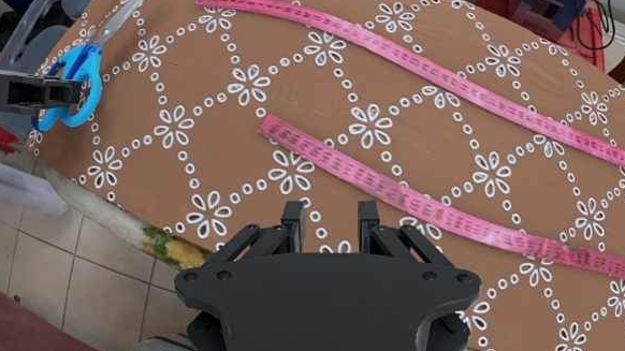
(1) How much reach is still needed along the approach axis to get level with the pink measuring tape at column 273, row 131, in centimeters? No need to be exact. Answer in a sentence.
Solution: Projected onto the approach axis, the distance from the fingertips to the pink measuring tape comes to 13cm.
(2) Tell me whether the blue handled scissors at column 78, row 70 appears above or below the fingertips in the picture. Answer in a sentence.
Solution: The blue handled scissors at column 78, row 70 appears above the fingertips in the picture.
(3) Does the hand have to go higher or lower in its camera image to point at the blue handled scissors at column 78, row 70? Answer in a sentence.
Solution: In the camera picture, the jaws need to travel toward the blue handled scissors at column 78, row 70 by going up.
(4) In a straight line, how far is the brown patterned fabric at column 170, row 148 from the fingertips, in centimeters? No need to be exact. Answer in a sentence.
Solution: The distance from the fingertips to the brown patterned fabric is 18cm.
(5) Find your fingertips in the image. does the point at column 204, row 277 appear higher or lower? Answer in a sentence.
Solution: In the image, the point at column 204, row 277 appears lower than the fingertips.
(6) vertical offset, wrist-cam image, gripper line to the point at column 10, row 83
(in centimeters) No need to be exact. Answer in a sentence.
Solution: The up/down move of the end effector in its own frame that lines it up with the point at column 10, row 83 is 7cm up.
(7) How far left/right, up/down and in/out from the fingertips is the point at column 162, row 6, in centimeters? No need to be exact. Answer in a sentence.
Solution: The displacement from the fingertips to the point at column 162, row 6 in the end-effector frame is 17cm to the left, 13cm up and 20cm forward.
